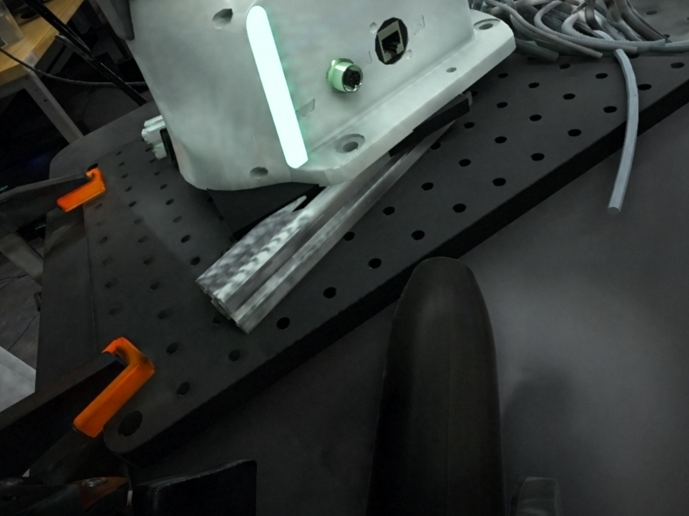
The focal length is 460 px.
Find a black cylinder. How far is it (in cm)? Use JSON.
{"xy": [426, 437], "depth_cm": 12.8}
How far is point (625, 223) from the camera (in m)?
0.21
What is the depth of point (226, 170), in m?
0.24
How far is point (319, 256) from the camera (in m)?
0.23
